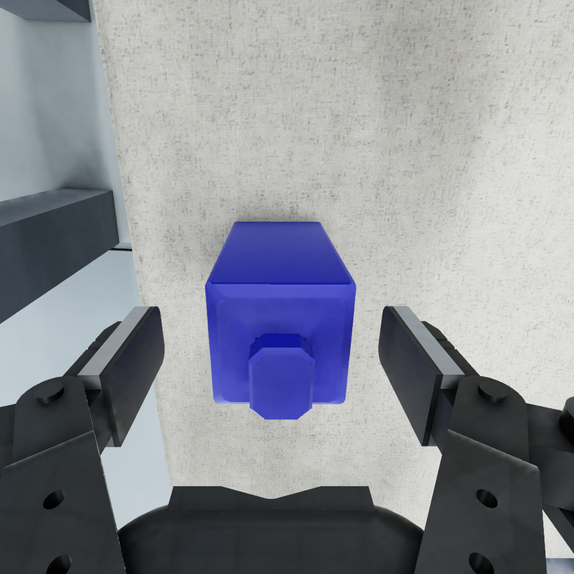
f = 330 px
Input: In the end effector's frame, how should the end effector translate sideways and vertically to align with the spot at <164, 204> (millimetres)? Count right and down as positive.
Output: -53, -32
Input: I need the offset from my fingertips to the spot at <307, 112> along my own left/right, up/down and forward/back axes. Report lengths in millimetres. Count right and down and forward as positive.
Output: +16, -73, +63
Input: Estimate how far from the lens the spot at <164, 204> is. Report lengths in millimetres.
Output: 166
